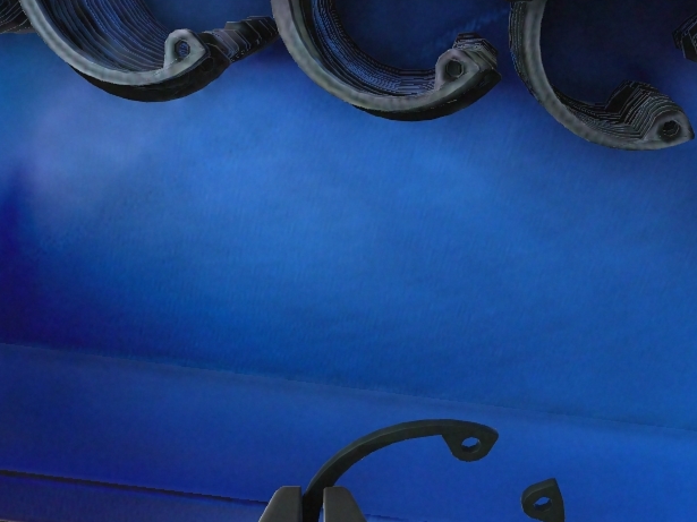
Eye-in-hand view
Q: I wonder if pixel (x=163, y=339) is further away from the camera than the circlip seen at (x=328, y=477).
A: Yes.
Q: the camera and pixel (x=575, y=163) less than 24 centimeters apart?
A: Yes.
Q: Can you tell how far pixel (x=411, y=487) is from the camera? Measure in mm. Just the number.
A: 171
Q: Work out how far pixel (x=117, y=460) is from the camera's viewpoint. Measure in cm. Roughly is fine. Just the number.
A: 16
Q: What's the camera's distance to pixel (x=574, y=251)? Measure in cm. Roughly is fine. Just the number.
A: 17
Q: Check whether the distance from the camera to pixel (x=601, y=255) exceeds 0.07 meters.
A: Yes.
